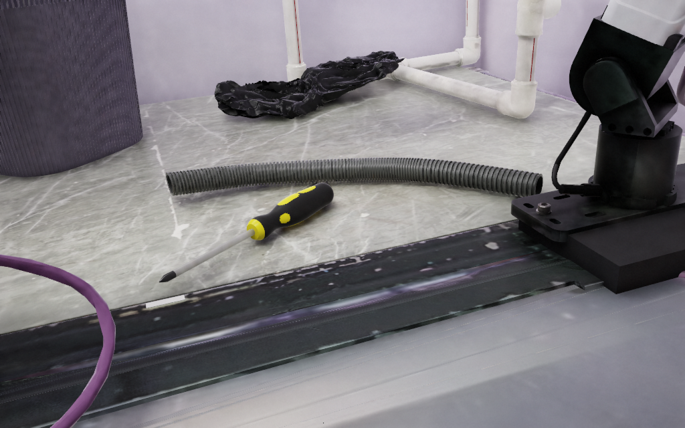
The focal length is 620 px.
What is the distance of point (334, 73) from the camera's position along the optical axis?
3.364 ft

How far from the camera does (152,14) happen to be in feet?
3.459

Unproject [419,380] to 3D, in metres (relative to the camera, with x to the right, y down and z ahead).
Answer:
(0.046, 0.099, 0.369)

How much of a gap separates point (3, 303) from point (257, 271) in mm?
200

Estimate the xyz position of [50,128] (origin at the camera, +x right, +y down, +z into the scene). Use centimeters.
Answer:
(-35.4, -10.4, 75.0)

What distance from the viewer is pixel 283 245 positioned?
54.9 centimetres

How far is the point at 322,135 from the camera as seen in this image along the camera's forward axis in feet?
2.791

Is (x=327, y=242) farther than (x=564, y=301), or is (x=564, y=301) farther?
(x=327, y=242)

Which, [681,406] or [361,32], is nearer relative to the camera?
[681,406]

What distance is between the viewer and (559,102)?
0.926 meters

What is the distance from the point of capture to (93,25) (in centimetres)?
76.5

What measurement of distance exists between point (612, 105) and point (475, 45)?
2.547 ft

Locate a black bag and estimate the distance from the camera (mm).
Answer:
(248, 96), 954 mm

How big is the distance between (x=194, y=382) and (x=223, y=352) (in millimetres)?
32

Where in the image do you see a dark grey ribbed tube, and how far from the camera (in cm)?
(269, 171), 67.0 cm

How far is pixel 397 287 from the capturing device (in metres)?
0.467

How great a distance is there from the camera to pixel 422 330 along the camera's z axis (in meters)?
0.415

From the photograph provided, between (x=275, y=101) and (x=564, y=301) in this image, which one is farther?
(x=275, y=101)

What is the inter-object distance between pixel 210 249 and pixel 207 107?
0.550 metres
